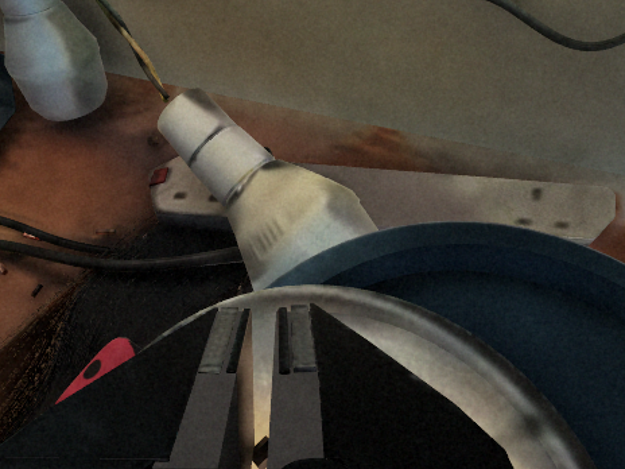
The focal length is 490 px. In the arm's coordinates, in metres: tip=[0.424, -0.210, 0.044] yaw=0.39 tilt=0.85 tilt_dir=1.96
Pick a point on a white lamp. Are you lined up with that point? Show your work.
White lamp: pixel (241, 179)
Going straight down, the gripper lands at: (270, 439)
Gap right in the picture: about -0.018 m
Gap up in the picture: about 0.130 m
Picture right, in the arm's axes = (cos(yaw), sin(yaw)) = (cos(0.39), sin(0.39)) = (0.925, 0.380)
Picture up, in the arm's axes = (-sin(yaw), cos(yaw)) = (-0.380, 0.925)
Move = gap right * picture right + gap up * picture up = -0.018 * (0.925, 0.380) + 0.130 * (-0.380, 0.925) = (-0.066, 0.113) m
Target = tip + move = (0.424, -0.210) + (-0.066, 0.113) = (0.358, -0.097) m
Distance to move = sqrt((-0.066)^2 + 0.113^2) = 0.131 m
Lined up (within 0.02 m)? 0.131 >= 0.02, so no
